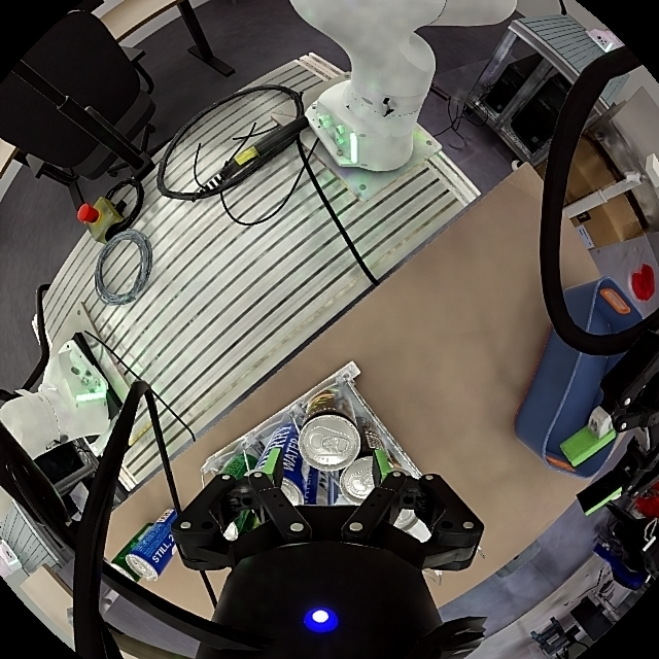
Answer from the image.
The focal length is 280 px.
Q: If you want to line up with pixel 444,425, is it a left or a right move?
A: right
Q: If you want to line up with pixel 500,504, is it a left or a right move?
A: right
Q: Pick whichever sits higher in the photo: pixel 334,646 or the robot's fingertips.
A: the robot's fingertips
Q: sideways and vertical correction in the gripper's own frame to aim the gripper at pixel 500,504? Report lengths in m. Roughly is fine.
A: right 0.29 m / down 0.20 m
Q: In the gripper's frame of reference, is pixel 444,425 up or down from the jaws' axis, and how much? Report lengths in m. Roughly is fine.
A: down 0.04 m
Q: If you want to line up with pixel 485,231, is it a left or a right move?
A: right
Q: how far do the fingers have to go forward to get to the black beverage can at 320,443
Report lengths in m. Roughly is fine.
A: 0.02 m
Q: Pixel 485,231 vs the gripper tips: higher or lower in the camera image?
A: higher
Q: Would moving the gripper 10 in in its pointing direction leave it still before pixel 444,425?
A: no
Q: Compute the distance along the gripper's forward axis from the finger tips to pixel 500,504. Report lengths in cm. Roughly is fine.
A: 15 cm
